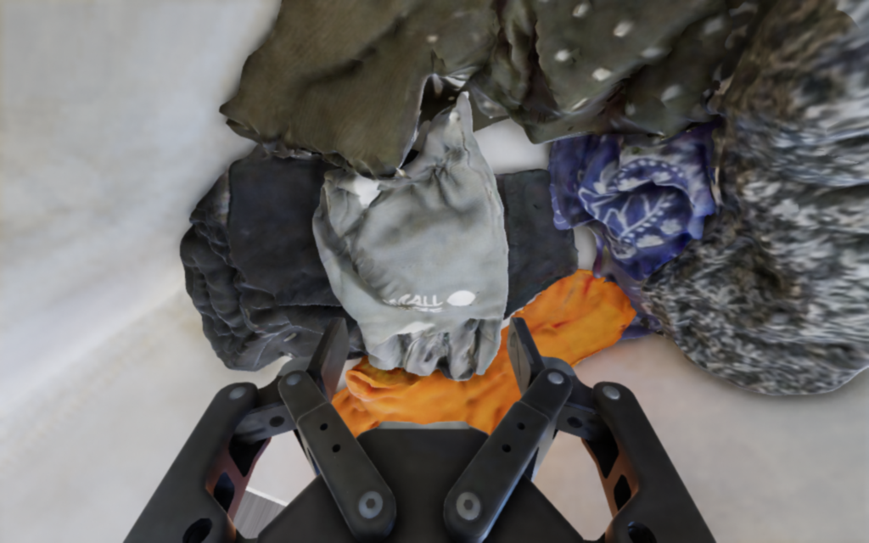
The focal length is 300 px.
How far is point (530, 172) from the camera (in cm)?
17.7
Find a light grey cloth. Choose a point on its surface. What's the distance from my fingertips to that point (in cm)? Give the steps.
Where the fingertips would meet: at (427, 317), depth ~ 17.2 cm
Light grey cloth: at (439, 300), depth ~ 15.9 cm
Ahead = object depth - fingertip depth = 15.9 - 17.2 = -1.3 cm
Right of the fingertips ~ 0.6 cm
Down from the fingertips ~ -1.0 cm
Total distance = sqrt(ahead**2 + right**2 + down**2) = sqrt((-1.3)**2 + 0.6**2 + (-1.0)**2) = 1.7 cm
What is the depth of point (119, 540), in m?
0.155
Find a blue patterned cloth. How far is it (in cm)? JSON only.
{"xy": [658, 201], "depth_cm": 14.3}
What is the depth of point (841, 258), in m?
0.104
